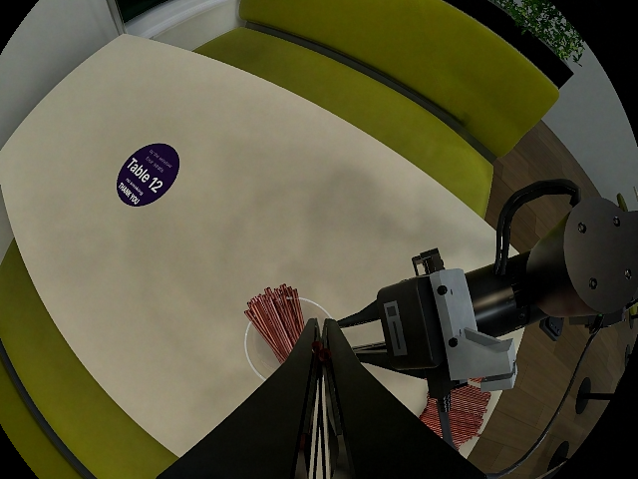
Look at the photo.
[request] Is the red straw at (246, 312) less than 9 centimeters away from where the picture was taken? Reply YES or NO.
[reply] NO
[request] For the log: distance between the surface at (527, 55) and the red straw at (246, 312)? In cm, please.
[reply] 120.1 centimeters
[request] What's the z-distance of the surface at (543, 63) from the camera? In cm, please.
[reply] 52.2 centimeters
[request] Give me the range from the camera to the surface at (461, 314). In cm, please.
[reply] 10.7 centimeters
